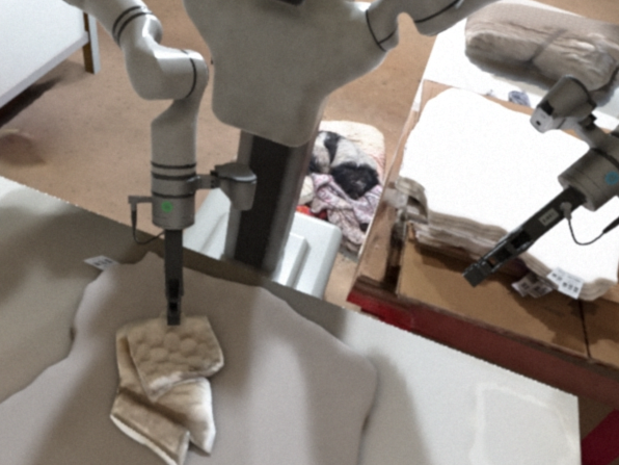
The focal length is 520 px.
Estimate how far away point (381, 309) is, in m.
1.078
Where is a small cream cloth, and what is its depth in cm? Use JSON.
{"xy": [165, 357], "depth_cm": 72.2}
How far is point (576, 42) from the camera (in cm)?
175.7
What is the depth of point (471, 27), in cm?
187.8
